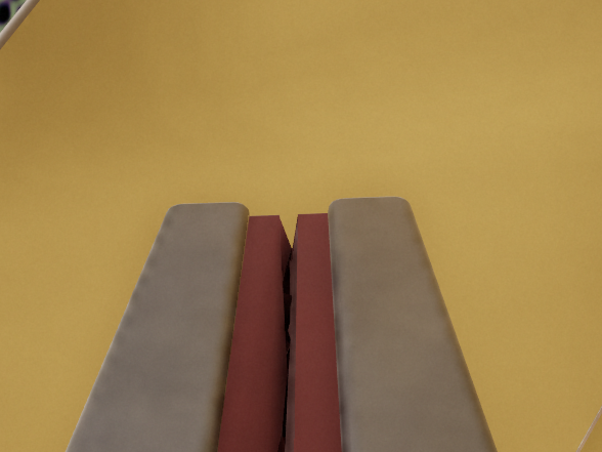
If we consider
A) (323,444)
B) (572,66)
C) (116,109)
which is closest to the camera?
(323,444)

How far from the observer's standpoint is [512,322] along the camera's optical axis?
14.1 centimetres

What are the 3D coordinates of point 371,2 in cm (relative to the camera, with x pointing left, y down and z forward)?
(-0.9, -2.8, 13.5)

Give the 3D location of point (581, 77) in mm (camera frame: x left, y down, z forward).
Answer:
(-39, -20, 146)

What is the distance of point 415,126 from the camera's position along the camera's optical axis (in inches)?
5.39

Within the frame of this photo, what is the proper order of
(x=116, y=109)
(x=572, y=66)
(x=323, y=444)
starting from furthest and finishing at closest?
1. (x=572, y=66)
2. (x=116, y=109)
3. (x=323, y=444)

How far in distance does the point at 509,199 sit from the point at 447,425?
10.0cm

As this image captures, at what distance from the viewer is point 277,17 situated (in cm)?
13.1

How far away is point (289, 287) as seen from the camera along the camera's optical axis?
0.064m

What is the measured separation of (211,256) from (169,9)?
0.232 ft

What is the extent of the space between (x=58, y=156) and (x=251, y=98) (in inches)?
0.94

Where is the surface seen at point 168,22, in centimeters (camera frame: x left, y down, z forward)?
(1.6, -2.4, 12.6)

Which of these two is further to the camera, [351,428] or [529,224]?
[529,224]

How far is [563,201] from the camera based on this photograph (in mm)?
144

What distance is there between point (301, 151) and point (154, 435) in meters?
0.089

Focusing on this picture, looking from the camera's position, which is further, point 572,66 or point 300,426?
point 572,66

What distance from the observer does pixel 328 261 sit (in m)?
0.062

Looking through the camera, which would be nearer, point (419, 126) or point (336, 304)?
point (336, 304)

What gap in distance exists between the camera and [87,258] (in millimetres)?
123

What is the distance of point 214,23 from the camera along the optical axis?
0.421 feet

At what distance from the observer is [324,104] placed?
0.436 ft
